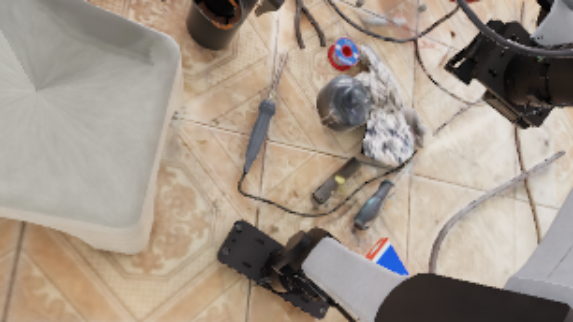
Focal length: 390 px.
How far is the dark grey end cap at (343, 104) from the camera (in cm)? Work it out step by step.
True span: about 9.9 cm
Edges: (343, 74), (343, 132)
Span in the image = 132 - 74 = 58 px
Depth = focal length * true span / span in the image = 390 * 9.9 / 58 = 66.6 cm
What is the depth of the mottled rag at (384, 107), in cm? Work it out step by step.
True span: about 20.1 cm
Edges: (381, 60), (389, 166)
Span in the image = sqrt((389 - 381)^2 + (166 - 60)^2) = 106 px
Depth = focal length * true span / span in the image = 390 * 20.1 / 106 = 74.0 cm
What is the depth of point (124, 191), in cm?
40.2
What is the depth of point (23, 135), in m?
0.37
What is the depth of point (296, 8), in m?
0.69
